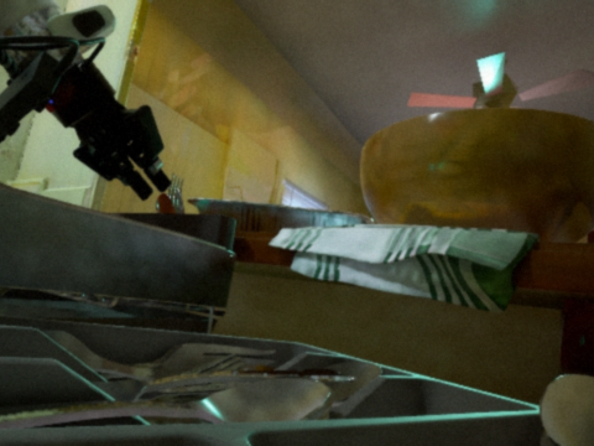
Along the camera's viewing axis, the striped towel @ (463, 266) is 352 millimetres out.
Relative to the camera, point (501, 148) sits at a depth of 394 millimetres.
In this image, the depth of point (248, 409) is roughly 173 millimetres.
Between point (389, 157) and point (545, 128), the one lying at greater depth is point (389, 157).
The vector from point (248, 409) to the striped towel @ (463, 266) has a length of 246 millimetres.
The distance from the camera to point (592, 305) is 329 millimetres.
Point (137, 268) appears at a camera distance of 333 millimetres.
